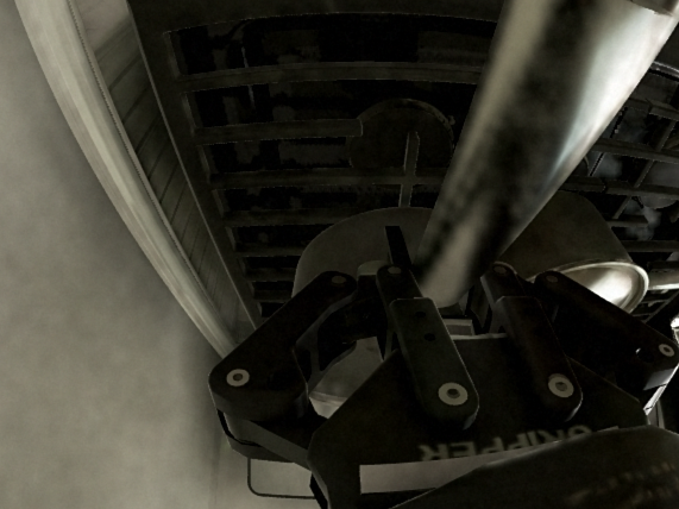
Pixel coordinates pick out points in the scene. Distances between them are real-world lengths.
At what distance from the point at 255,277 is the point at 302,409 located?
0.371 metres

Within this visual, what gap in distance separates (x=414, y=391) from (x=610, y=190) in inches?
14.19

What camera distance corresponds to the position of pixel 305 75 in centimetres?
23.9

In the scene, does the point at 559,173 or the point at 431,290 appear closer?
the point at 559,173

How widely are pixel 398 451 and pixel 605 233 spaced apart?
12.17 inches

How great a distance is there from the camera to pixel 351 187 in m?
0.420

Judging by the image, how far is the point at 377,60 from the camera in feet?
0.968

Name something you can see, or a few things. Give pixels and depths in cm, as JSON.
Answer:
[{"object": "grate", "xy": [151, 2], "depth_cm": 18.6}]

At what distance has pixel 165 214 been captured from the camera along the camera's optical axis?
1.561 ft

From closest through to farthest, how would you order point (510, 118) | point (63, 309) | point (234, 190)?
point (510, 118) → point (63, 309) → point (234, 190)

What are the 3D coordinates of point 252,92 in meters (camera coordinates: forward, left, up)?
(0.301, 0.074, 0.138)

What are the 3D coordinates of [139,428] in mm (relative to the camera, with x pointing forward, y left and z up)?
(388, 244, -210)

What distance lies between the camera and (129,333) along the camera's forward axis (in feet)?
1.276

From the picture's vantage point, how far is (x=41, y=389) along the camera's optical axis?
9.18 inches

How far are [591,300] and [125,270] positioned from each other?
1.407 ft

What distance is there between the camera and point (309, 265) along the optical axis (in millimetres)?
206

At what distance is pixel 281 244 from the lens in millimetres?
405

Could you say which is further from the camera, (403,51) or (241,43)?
(403,51)
